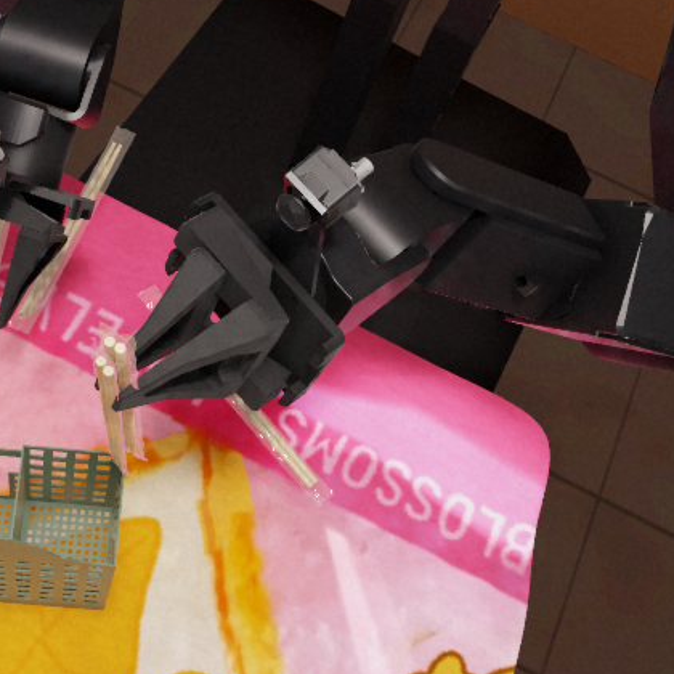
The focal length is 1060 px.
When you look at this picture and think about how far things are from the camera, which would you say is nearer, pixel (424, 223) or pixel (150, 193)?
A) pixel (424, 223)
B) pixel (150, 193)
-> A)
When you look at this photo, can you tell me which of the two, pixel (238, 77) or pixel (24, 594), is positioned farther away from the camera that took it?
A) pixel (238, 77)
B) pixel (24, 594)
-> A)
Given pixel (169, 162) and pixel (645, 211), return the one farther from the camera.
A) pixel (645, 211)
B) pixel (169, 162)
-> B)
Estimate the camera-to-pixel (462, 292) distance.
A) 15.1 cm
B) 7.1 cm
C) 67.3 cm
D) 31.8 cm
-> C)
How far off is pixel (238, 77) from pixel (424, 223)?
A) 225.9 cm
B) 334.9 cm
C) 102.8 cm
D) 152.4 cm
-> C)
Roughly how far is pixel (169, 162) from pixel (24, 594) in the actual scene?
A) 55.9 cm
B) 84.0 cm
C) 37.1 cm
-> B)
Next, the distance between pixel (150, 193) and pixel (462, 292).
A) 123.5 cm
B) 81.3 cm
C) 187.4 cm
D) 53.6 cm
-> B)
